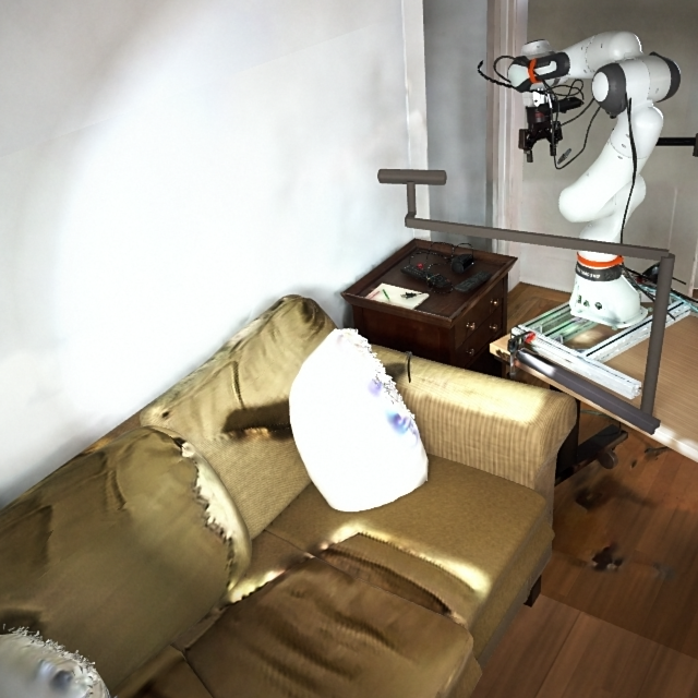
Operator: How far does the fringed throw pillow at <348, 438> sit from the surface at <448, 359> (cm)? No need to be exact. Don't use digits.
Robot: Seventy-one centimetres.
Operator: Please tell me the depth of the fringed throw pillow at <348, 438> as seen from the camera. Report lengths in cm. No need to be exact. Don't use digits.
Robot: Two hundred six centimetres.
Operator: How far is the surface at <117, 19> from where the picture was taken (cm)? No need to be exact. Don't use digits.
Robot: One hundred eighty centimetres.
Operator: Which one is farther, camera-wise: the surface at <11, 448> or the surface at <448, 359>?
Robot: The surface at <448, 359>.
